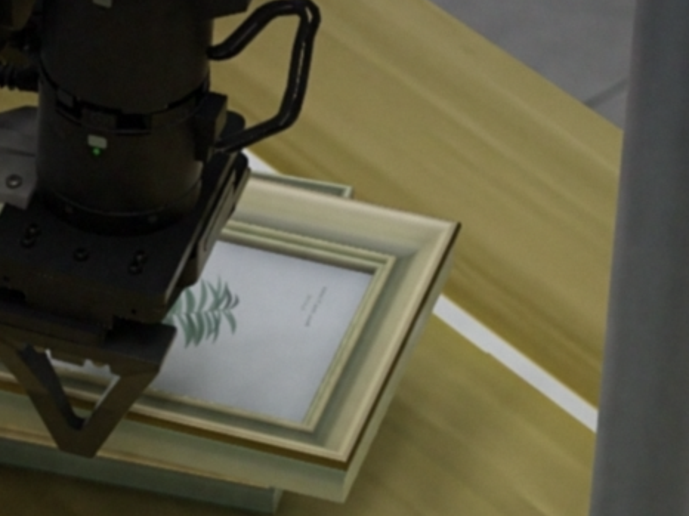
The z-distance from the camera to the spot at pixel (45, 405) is 4ft.
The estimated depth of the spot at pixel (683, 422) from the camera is 2ft.
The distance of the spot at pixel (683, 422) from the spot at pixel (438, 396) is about 3ft.
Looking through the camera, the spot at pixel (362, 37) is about 5ft away.
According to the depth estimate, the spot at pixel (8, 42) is 4ft from the camera.
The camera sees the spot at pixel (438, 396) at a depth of 5ft.
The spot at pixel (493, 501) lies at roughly 5ft from the camera.
